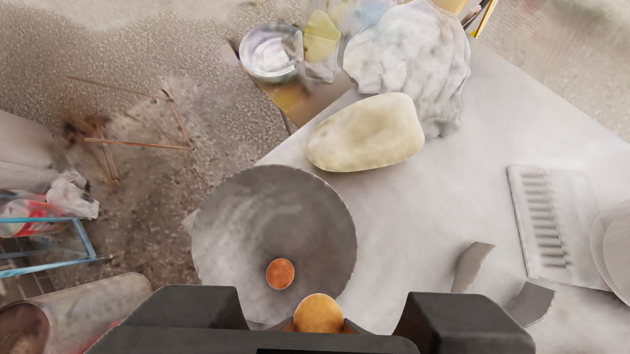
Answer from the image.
### I'd like to know the width of the fried ball @ (275, 271). Give it in cm. Just the number.
3.4

### The fried ball @ (275, 271) or the plastic bag @ (417, 52), which one's closer?
fried ball

### Depth-wise, which is further back, the round dish @ (262, 42) or the white rectangular slab @ (541, 202)?
round dish

